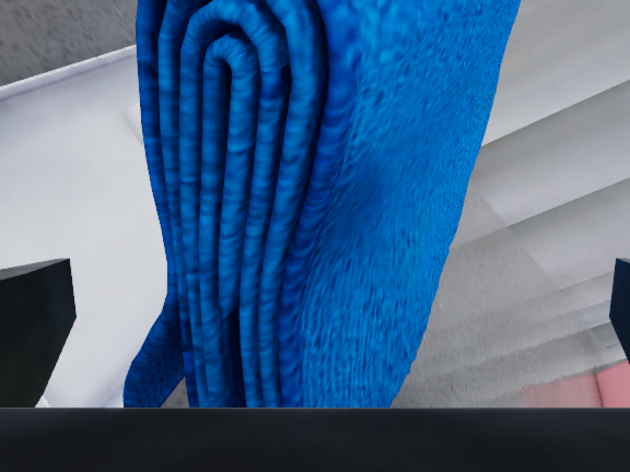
<question>Estimate the distance from the camera to the point at (x=456, y=11).</question>
<answer>110 mm</answer>
<question>Is the point at (x=94, y=79) more in the foreground than the point at (x=365, y=209)? (yes/no)</question>
<answer>No</answer>
<question>camera to the point at (x=35, y=154) distance pls</question>
<answer>245 mm</answer>
<question>Which of the point at (x=408, y=87) and the point at (x=453, y=316) is the camera farther from?</question>
<answer>The point at (x=453, y=316)</answer>
<question>What distance is the point at (x=210, y=60) from the camera at?</question>
<answer>88 mm</answer>
<question>Length of the straight line joining the point at (x=35, y=154) and the point at (x=94, y=79)?</question>
<answer>55 mm</answer>
